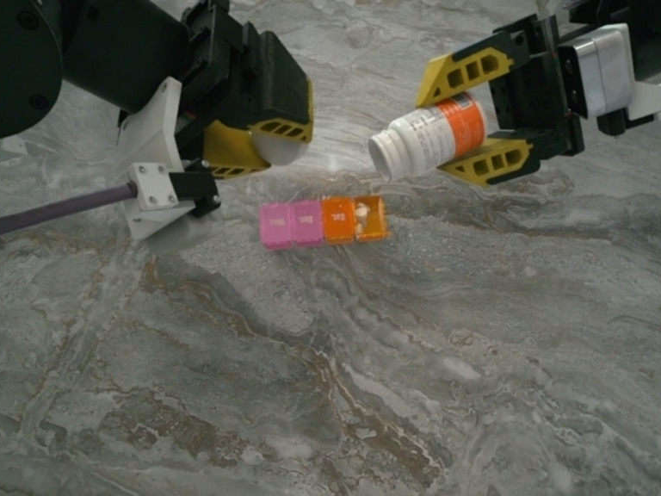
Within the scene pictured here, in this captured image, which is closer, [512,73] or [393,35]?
[512,73]

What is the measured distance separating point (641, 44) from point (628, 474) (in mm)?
326

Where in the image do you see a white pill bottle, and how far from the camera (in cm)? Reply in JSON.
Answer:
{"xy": [416, 132], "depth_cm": 27.9}

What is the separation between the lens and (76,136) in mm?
446

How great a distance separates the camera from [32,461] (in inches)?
13.37

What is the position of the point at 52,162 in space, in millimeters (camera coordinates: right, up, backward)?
(-287, 88, -436)

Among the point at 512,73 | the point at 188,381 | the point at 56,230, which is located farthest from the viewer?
the point at 56,230

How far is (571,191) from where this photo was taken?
1.324 ft

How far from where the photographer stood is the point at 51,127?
45.1 centimetres

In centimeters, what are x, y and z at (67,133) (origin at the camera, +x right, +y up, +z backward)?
(-27.8, 12.2, -44.8)

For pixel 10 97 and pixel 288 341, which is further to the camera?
pixel 288 341

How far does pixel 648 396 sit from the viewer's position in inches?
13.24

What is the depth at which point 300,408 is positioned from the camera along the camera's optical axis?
0.34 meters

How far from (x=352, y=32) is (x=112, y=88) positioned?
35.4 cm

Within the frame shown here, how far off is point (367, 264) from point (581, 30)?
0.806 feet

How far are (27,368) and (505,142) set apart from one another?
0.44m

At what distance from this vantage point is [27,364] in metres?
0.37

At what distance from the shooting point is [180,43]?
21.4 cm
